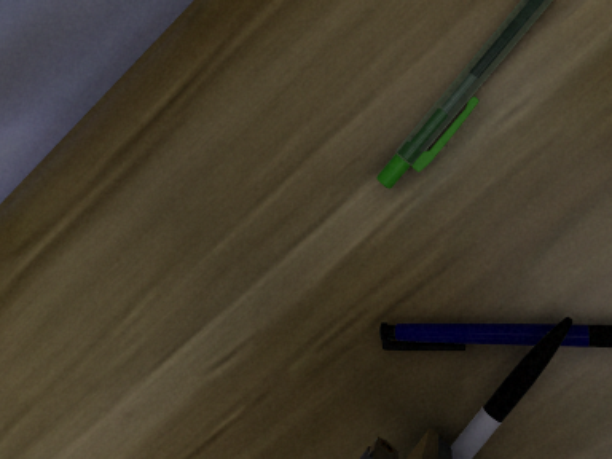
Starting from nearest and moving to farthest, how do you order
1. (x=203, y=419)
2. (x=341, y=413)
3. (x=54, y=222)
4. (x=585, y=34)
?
(x=585, y=34) → (x=341, y=413) → (x=203, y=419) → (x=54, y=222)

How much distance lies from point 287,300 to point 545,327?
12.2 cm

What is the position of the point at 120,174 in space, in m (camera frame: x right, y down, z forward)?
(-0.100, -0.030, 0.378)

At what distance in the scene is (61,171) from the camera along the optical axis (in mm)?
389

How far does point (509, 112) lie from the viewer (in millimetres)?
318

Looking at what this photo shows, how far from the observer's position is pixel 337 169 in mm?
342

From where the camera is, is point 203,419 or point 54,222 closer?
point 203,419

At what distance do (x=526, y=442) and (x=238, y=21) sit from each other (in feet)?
0.804

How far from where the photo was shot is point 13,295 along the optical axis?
0.400 m

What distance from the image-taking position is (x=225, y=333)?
36.1 centimetres

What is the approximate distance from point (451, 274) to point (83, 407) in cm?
21.5

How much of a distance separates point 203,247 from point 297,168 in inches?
2.57

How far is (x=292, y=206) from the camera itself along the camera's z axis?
1.145ft

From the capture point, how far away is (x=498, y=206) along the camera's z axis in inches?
12.60

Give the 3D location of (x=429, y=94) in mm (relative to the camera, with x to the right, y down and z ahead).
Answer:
(58, -63, 328)

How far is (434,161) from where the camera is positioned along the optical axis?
0.328 m

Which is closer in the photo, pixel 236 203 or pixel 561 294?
pixel 561 294
